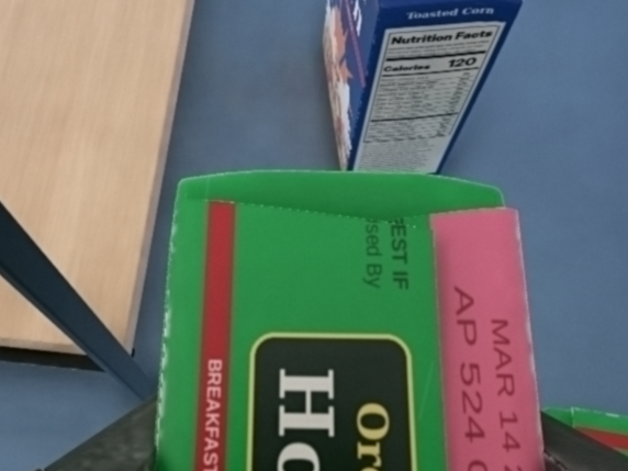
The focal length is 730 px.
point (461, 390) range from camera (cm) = 8.5
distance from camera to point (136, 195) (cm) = 26.8
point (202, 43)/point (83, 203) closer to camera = point (83, 203)
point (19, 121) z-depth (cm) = 27.6
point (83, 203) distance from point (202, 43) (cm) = 11.8
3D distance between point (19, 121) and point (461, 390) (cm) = 24.0
